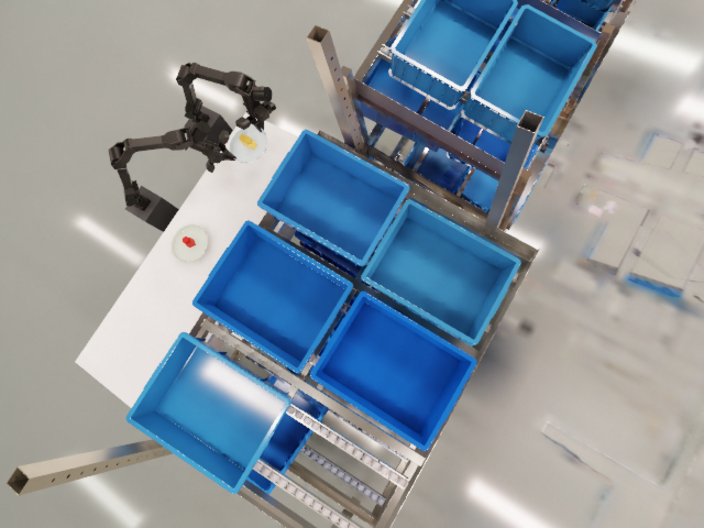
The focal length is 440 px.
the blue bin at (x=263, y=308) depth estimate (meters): 1.77
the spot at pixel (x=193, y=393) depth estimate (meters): 1.72
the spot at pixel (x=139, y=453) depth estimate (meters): 1.49
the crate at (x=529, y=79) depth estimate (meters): 1.67
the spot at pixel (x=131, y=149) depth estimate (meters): 1.74
